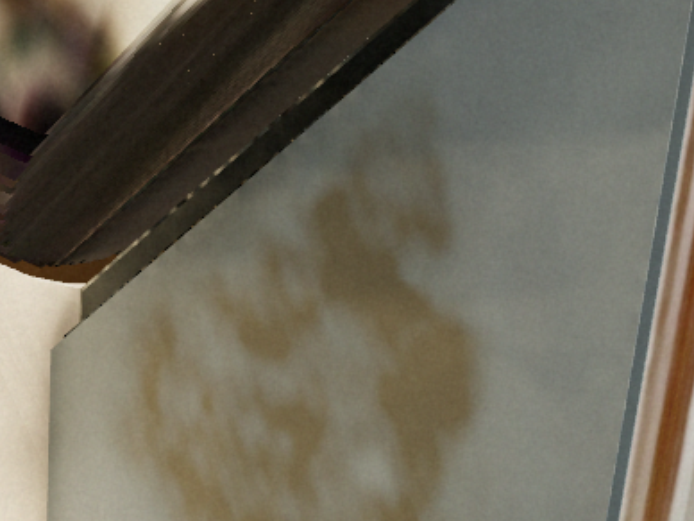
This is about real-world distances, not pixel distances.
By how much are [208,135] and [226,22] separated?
4.2 centimetres

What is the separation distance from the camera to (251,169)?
22.1 cm

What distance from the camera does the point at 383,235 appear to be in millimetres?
200

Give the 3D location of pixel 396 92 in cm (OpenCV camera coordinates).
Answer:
(0.6, -1.9, 19.3)

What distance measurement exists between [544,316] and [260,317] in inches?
1.81

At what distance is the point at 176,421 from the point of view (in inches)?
9.26

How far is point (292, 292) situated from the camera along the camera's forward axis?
213mm

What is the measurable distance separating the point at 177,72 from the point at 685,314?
0.067 metres

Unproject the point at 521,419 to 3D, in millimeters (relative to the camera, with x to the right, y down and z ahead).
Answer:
(20, 18, 192)

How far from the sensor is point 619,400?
182 millimetres

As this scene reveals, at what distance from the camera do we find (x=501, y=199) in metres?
0.186

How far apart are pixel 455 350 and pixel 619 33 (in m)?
0.044

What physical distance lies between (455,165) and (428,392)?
0.029m

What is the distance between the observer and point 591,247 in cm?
18.0

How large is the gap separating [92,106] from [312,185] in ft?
0.099

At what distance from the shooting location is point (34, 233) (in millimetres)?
231

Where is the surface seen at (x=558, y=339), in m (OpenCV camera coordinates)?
(0.023, 0.009, 0.185)

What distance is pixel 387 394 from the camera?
20.5 cm
